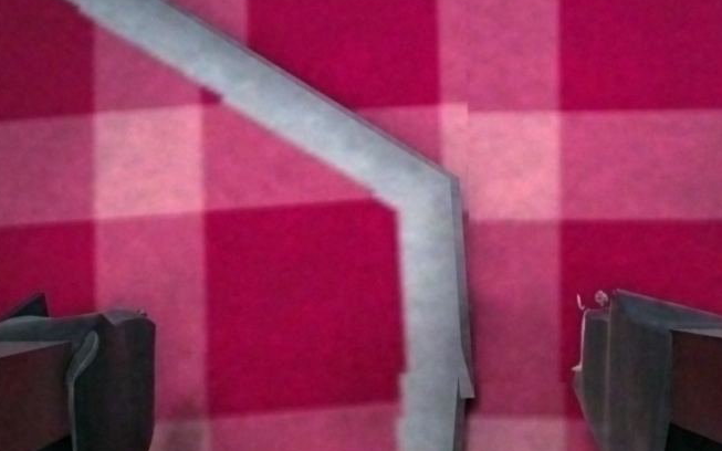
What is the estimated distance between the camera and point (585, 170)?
150 mm

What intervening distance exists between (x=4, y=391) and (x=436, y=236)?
7.0 cm

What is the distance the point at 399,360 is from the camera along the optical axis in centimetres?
14.3

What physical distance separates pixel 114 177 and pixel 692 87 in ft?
0.249

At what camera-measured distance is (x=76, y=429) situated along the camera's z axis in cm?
10.7

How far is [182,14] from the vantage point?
0.513 feet

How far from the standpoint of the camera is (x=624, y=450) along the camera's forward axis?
11.6 cm

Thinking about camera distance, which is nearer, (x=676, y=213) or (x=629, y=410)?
(x=629, y=410)

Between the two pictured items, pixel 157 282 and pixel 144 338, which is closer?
pixel 144 338

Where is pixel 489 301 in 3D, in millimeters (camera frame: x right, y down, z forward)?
(16, 10, 148)

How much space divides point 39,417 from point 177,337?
0.050 metres

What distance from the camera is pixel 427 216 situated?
14.7 cm

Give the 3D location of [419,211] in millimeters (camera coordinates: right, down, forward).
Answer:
(7, -2, 147)

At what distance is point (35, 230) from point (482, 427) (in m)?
0.063

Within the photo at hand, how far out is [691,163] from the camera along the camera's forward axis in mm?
148

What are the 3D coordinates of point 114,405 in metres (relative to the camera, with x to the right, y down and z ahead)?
(-0.025, 0.018, 0.115)

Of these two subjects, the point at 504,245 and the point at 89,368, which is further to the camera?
the point at 504,245

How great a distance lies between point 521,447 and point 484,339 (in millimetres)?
14

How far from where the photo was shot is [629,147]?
15.0 centimetres

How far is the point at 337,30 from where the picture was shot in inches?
6.22

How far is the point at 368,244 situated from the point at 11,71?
5.4 centimetres
